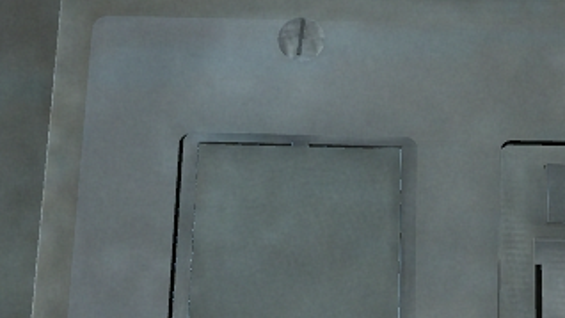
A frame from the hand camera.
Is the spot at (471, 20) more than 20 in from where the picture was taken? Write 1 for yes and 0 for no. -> 0
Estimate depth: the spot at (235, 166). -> Looks like 7.2 in.
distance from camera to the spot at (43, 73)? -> Close to 7.7 in.
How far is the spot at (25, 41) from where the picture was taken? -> Maybe 7.8 in.
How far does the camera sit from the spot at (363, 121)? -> About 7.3 in from the camera.
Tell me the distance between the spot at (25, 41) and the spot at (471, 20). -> My estimate is 2.6 in.
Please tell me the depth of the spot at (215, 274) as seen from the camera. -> 7.1 in, roughly.
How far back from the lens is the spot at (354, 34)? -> Depth: 7.5 in.
